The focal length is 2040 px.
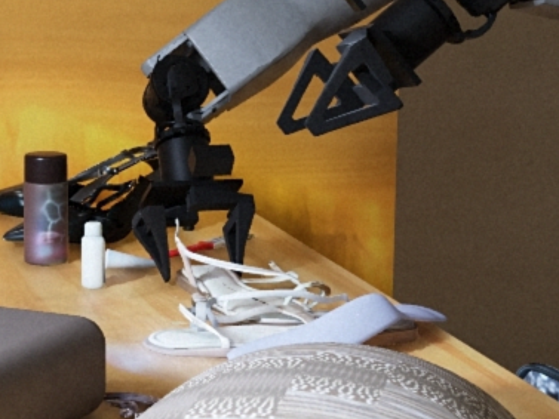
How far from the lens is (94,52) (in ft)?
8.642

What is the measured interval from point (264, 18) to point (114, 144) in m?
0.490

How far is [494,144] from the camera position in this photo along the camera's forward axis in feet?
13.393

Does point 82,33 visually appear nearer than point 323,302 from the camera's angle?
No

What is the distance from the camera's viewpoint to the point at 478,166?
408.0cm

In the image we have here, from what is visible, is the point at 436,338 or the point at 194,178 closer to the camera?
the point at 436,338

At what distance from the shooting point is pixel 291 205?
274.9cm

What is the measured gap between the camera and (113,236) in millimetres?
2392

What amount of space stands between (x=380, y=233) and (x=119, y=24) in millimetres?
466

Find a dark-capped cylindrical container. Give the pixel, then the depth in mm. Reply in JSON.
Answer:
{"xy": [39, 246], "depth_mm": 2245}

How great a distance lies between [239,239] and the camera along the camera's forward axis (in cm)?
218.1

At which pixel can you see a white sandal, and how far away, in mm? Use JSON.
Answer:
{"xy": [215, 283], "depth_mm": 2107}

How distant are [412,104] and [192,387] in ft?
8.406

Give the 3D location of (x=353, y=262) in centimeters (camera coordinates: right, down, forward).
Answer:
(10.1, 7.3, 279.0)

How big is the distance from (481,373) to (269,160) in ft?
3.120

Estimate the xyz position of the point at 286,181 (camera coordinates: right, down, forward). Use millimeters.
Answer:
(10, -38, 2742)

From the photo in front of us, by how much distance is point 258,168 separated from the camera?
8.946 ft

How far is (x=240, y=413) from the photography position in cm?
143.6

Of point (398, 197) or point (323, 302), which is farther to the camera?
point (398, 197)
